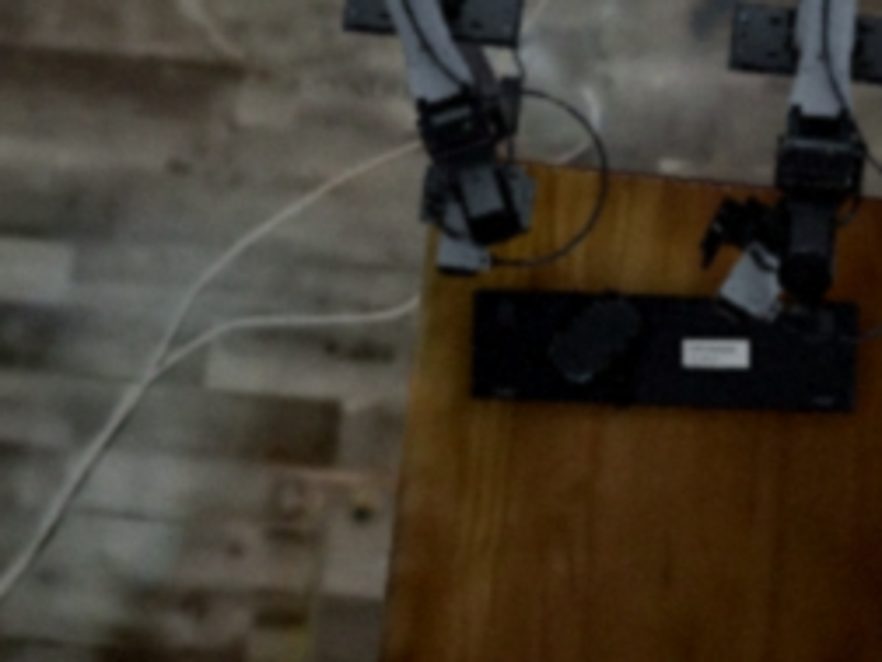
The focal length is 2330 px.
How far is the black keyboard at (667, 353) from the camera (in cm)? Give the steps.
Real size ≈ 44.3 cm
Opposite edges: (473, 338), (857, 369)
Size in the image = sqrt((857 - 473)^2 + (369 - 338)^2) = 385 px
Distance from the camera = focal length * real size / size in the image = 2330 * 44.3 / 385 = 268.1 cm
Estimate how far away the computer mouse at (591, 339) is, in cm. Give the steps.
Real size ≈ 11.2 cm
Opposite edges: (558, 367), (633, 305)
Size in the image = sqrt((633 - 558)^2 + (367 - 305)^2) = 97 px
Distance from the camera = focal length * real size / size in the image = 2330 * 11.2 / 97 = 269.0 cm
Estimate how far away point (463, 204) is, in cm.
244.7
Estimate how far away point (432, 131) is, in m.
2.390
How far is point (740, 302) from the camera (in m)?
2.366
